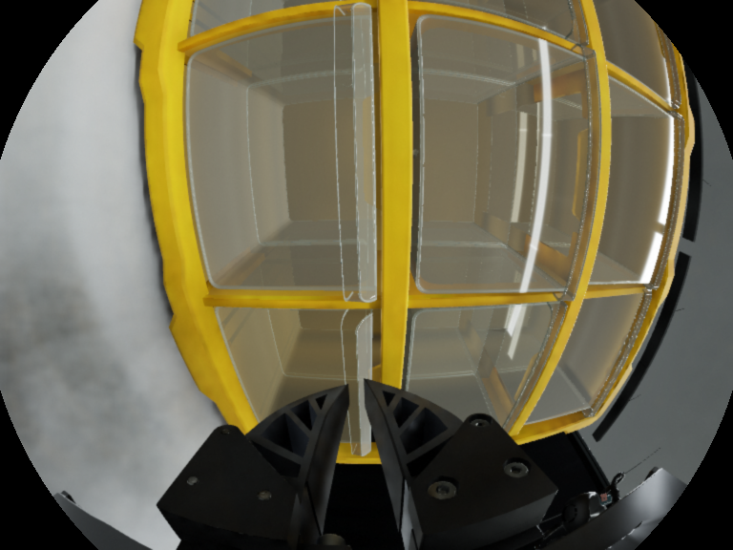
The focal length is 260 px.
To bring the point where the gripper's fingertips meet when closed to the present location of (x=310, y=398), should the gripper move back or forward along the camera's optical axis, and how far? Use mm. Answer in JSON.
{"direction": "back", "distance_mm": 22}

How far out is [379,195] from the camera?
0.305ft

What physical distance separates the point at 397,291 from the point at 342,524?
1616mm

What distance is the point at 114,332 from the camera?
7.1cm

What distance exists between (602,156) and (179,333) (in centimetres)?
21.5

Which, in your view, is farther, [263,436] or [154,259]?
[154,259]

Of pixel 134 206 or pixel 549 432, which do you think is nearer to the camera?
pixel 134 206

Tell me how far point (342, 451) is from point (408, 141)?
18.4 cm

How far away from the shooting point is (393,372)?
4.72 inches

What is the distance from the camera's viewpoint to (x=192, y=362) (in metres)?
0.114

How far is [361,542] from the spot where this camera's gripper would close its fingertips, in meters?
1.532

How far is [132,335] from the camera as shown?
8.1 cm

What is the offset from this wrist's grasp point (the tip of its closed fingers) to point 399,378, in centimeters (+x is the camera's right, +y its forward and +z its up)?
(2.1, 0.8, 0.4)

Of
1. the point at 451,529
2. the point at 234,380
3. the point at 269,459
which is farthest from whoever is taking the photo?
the point at 234,380

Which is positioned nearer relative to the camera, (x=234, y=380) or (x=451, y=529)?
(x=451, y=529)

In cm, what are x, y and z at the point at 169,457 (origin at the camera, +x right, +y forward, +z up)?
(-10.1, 8.6, -9.4)

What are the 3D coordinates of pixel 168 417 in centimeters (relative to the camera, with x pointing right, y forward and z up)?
(-10.1, 9.5, -7.3)

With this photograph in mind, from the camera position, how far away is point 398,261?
9.7cm

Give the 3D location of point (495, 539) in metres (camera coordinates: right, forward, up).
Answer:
(0.023, 0.026, -0.046)

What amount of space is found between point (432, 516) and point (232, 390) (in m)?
0.137

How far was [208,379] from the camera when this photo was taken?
0.391 feet

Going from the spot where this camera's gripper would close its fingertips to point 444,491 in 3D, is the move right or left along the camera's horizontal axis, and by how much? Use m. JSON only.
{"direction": "right", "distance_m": 0.019}

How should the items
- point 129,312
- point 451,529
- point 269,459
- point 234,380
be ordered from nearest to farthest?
point 451,529 → point 269,459 → point 129,312 → point 234,380

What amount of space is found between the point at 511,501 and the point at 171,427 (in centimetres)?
14.8

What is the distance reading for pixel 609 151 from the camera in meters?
0.073

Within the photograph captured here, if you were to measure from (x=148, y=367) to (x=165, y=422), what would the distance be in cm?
3.1

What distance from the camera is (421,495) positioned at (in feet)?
0.109
